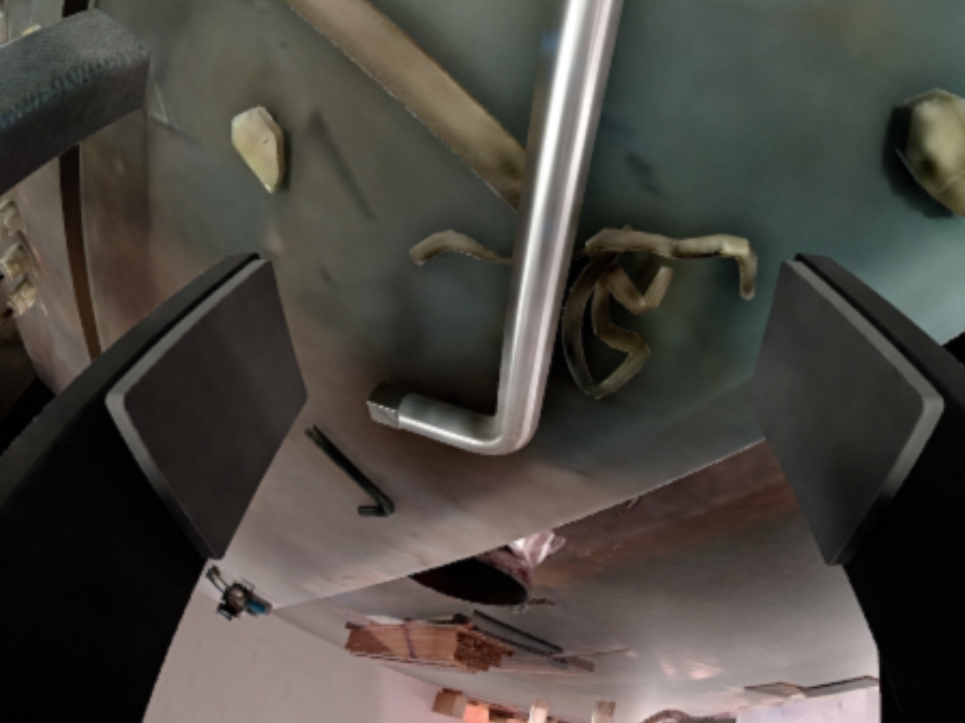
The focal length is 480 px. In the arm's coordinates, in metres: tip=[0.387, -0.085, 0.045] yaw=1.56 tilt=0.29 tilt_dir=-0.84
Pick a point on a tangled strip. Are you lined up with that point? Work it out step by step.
Tangled strip: pixel (607, 241)
Where the gripper would land: (569, 209)
Gap right in the image ~ 0.008 m
Gap up in the image ~ -0.011 m
Image right, in the arm's axes = (cos(yaw), sin(yaw)) = (cos(1.56), sin(1.56)) = (0.011, 1.000)
Image up, in the arm's axes = (-sin(yaw), cos(yaw)) = (-1.000, 0.011)
Move = gap right * image right + gap up * image up = 0.008 * (0.011, 1.000) + (-0.011) * (-1.000, 0.011) = (0.011, 0.008) m
Goal = tip + move = (0.387, -0.085) + (0.011, 0.008) = (0.398, -0.077) m
Length of the move = sqrt(0.011**2 + 0.008**2) = 0.014 m
Lined up (within 0.02 m)? 0.014 < 0.02, so yes
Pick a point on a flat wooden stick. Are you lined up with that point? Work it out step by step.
Flat wooden stick: pixel (464, 134)
Where the gripper would land: (569, 209)
Gap right in the image ~ -0.027 m
Gap up in the image ~ 0.014 m
Image right, in the arm's axes = (cos(yaw), sin(yaw)) = (cos(1.56), sin(1.56)) = (0.011, 1.000)
Image up, in the arm's axes = (-sin(yaw), cos(yaw)) = (-1.000, 0.011)
Move = gap right * image right + gap up * image up = -0.027 * (0.011, 1.000) + 0.014 * (-1.000, 0.011) = (-0.014, -0.027) m
Goal = tip + move = (0.387, -0.085) + (-0.014, -0.027) = (0.373, -0.112) m
Length of the move = sqrt((-0.014)**2 + (-0.027)**2) = 0.030 m
Lined up (within 0.02 m)? 0.030 >= 0.02, so no
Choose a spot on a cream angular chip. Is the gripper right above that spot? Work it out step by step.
Cream angular chip: pixel (256, 151)
Where the gripper would land: (569, 209)
Gap right in the image ~ -0.093 m
Gap up in the image ~ 0.012 m
Image right, in the arm's axes = (cos(yaw), sin(yaw)) = (cos(1.56), sin(1.56)) = (0.011, 1.000)
Image up, in the arm's axes = (-sin(yaw), cos(yaw)) = (-1.000, 0.011)
Move = gap right * image right + gap up * image up = -0.093 * (0.011, 1.000) + 0.012 * (-1.000, 0.011) = (-0.013, -0.093) m
Goal = tip + move = (0.387, -0.085) + (-0.013, -0.093) = (0.374, -0.178) m
Length of the move = sqrt((-0.013)**2 + (-0.093)**2) = 0.094 m
Lined up (within 0.02 m)? 0.094 >= 0.02, so no
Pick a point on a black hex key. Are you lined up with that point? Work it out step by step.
Black hex key: pixel (331, 447)
Where the gripper would land: (569, 209)
Gap right in the image ~ -0.119 m
Gap up in the image ~ -0.142 m
Image right, in the arm's axes = (cos(yaw), sin(yaw)) = (cos(1.56), sin(1.56)) = (0.011, 1.000)
Image up, in the arm's axes = (-sin(yaw), cos(yaw)) = (-1.000, 0.011)
Move = gap right * image right + gap up * image up = -0.119 * (0.011, 1.000) + (-0.142) * (-1.000, 0.011) = (0.141, -0.121) m
Goal = tip + move = (0.387, -0.085) + (0.141, -0.121) = (0.528, -0.206) m
Length of the move = sqrt(0.141**2 + (-0.121)**2) = 0.186 m
Lined up (within 0.02 m)? 0.186 >= 0.02, so no
